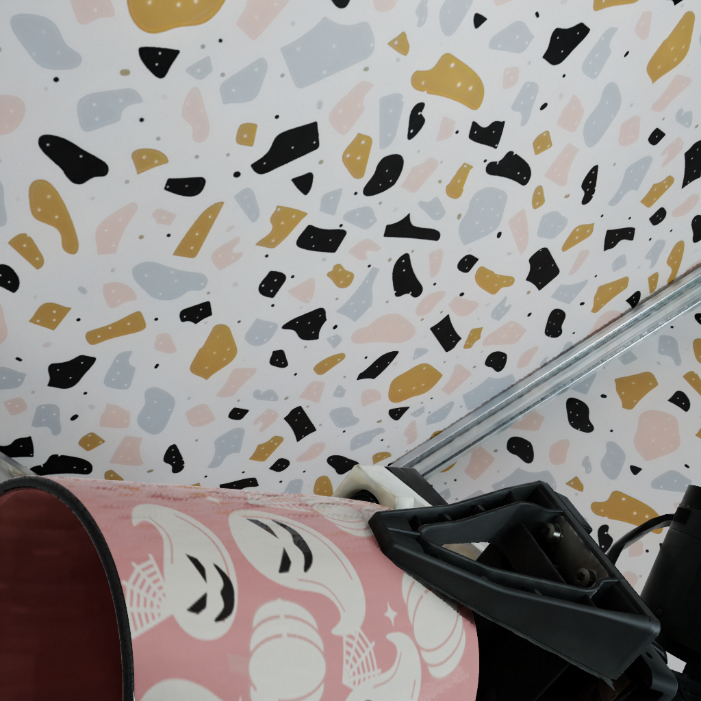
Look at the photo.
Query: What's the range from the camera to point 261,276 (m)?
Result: 0.693 m
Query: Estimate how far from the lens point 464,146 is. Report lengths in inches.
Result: 27.3 in
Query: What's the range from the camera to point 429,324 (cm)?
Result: 83.2 cm
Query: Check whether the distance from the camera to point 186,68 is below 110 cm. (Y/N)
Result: Y
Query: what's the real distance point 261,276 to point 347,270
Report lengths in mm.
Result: 85 mm
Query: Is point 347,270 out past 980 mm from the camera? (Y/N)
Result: N
